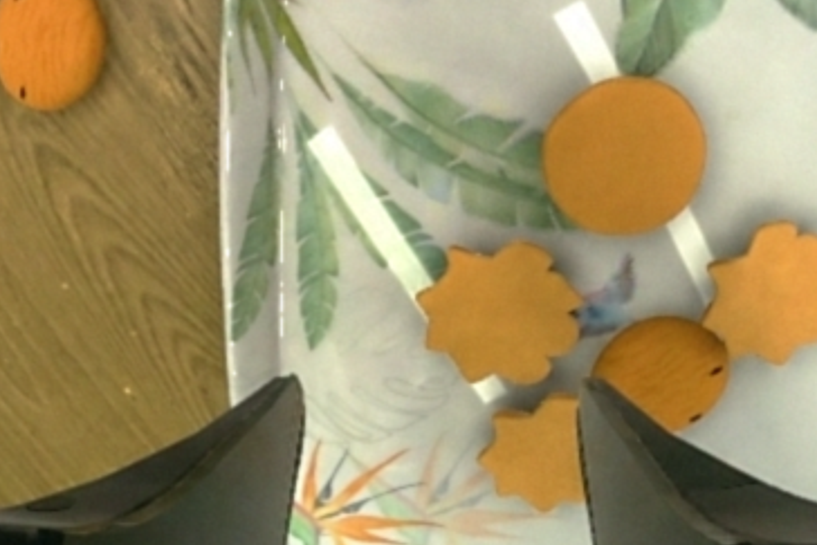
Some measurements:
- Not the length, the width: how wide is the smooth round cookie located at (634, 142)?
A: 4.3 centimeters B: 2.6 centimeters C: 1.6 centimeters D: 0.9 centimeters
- A
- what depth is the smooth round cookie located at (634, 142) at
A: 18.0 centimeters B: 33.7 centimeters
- A
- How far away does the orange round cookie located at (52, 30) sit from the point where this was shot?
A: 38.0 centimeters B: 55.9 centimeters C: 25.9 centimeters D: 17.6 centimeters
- D
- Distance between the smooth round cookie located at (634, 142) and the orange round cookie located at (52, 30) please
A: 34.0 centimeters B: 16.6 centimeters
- B
